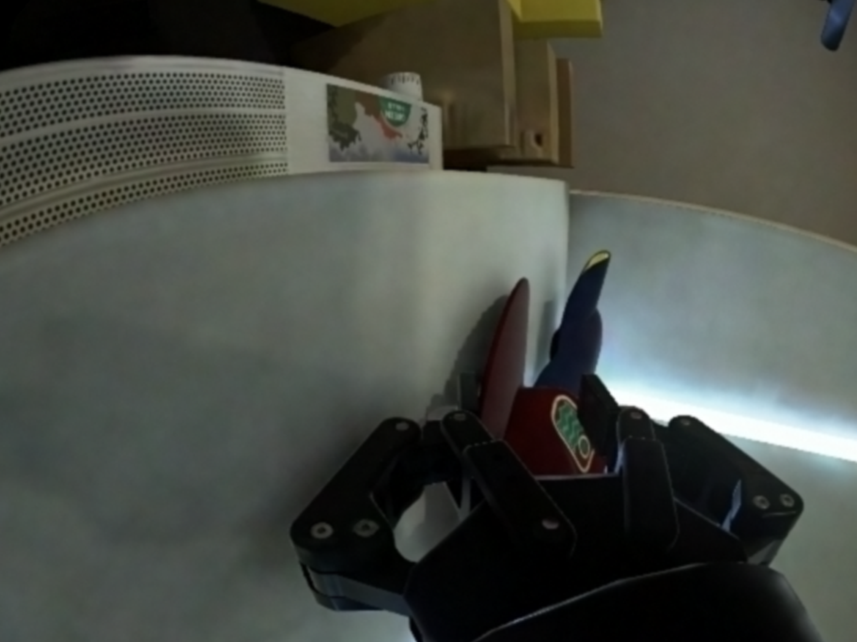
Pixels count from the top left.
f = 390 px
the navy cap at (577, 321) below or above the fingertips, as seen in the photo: above
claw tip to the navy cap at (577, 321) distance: 10 in
